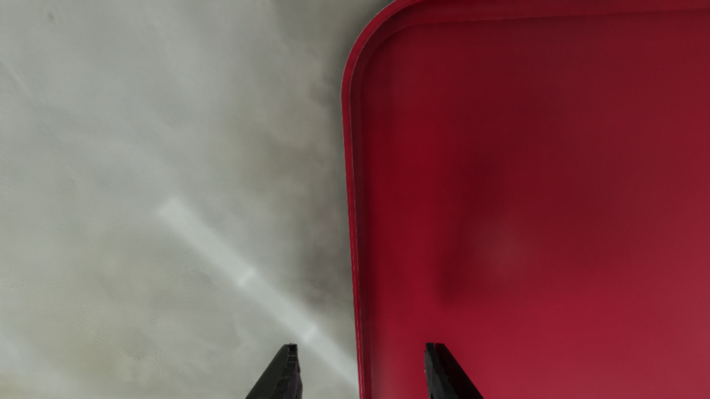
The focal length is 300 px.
Please determine how far apart point (548, 115) and point (20, 113) are. Measure in mm.

136 millimeters

Please determine how far apart point (179, 163) and point (463, 155) are. Measure in mm.

78 millimeters

Please determine how far apart point (64, 395) and point (131, 397) are. Measure in mm.

27 millimeters

Distance of point (548, 115) from the lens, in mm?

78 millimeters

I want the depth gap: how far behind point (309, 19) is point (131, 397), in mm?

53 millimeters

point (64, 395) or point (463, 155) nearer to camera

Point (463, 155)

